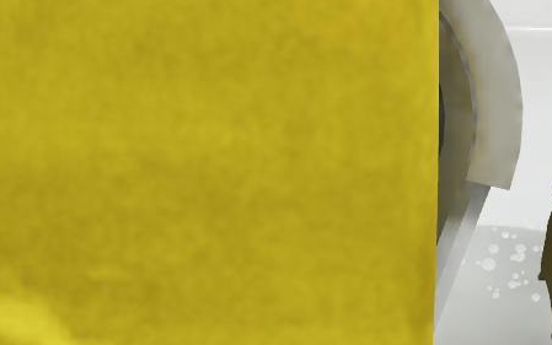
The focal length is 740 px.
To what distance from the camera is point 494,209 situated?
31.8 centimetres

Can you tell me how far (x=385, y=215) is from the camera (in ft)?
0.293

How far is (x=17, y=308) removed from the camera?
0.094m

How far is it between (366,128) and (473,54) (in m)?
0.034

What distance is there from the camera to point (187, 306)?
9.3 centimetres

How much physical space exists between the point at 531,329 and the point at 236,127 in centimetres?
28.2

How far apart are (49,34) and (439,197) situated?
6.4cm

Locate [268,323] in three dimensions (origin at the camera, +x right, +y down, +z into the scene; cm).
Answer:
(-0.1, 1.9, 9.2)

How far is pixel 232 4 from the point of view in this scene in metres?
0.090

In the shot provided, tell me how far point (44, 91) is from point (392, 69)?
0.140 feet

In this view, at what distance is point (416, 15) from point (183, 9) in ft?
0.092

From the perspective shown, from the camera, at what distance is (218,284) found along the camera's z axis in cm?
9.2

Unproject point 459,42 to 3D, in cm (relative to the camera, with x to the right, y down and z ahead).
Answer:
(2.8, -2.0, 11.4)

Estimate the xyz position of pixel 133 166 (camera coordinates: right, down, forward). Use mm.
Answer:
(-18, -1, 91)

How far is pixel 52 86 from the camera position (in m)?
0.091

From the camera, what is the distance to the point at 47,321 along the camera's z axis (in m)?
0.094

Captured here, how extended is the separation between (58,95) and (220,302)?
0.107 feet

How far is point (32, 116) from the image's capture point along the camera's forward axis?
0.092 meters
